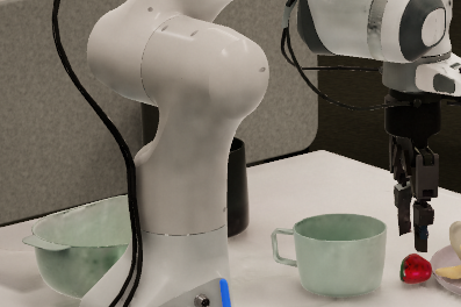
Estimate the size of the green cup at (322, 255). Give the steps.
Actual span ≈ 15.5 cm
Edge pixels: (272, 255), (385, 255)
Span in the image = 385 - 272 = 113 px
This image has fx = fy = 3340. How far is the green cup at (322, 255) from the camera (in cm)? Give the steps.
Depth = focal length · actual span / span in the image = 3340 · 15.5 / 113 = 458.1 cm
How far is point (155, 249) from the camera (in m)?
3.89
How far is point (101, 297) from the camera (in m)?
3.89
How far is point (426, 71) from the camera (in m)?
4.35
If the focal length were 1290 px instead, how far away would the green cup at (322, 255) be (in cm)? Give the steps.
Depth = focal length · actual span / span in the image = 1290 · 15.5 / 113 = 176.9 cm
